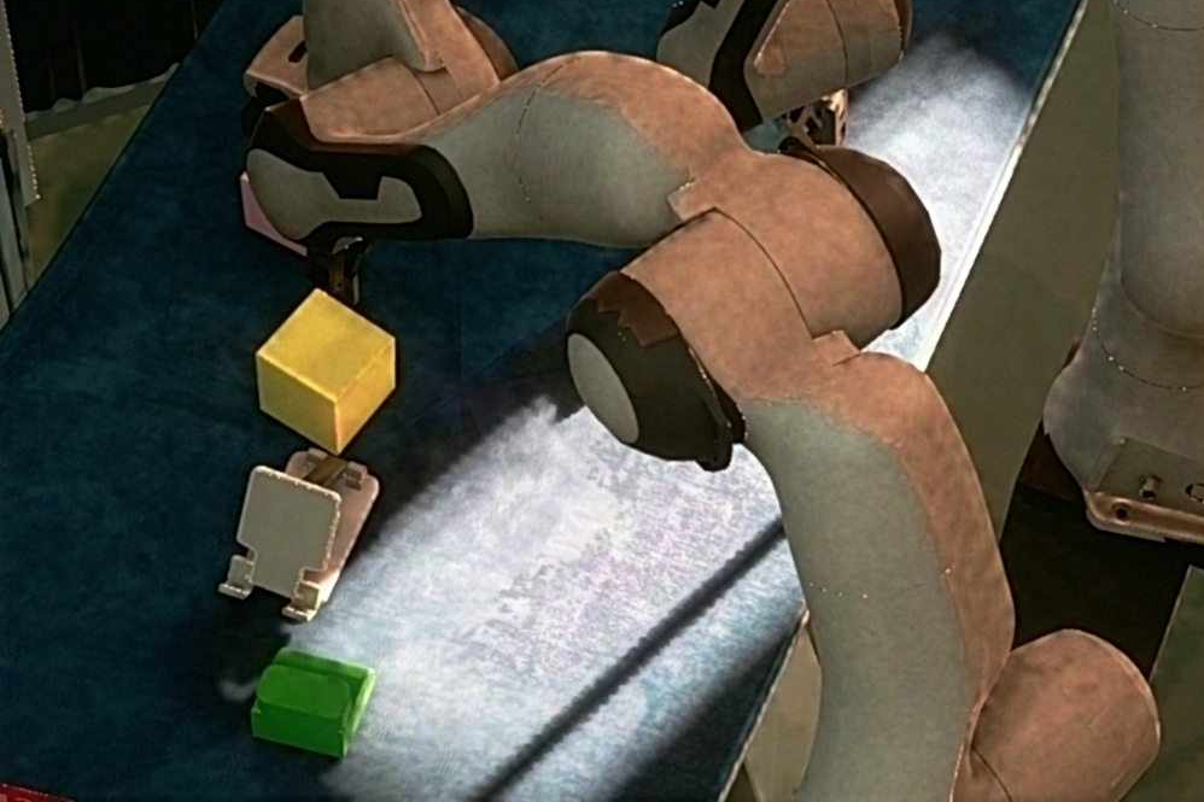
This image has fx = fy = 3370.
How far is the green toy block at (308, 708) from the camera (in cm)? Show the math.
Actual span ≈ 6.3 cm
Endpoints: (299, 747), (322, 657)
Span in pixels = √((322 − 299)² + (747 − 657)²) = 93 px
Depth = focal length × actual span ÷ span in pixels = 3370 × 6.3 ÷ 93 = 228.3 cm
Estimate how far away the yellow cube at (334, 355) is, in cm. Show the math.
Actual span ≈ 9.8 cm
Endpoints: (289, 425), (360, 316)
Span in pixels = √((360 − 289)² + (425 − 316)²) = 130 px
Depth = focal length × actual span ÷ span in pixels = 3370 × 9.8 ÷ 130 = 254.0 cm
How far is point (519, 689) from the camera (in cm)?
235.1
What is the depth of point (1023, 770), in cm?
190.2
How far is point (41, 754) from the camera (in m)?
2.296
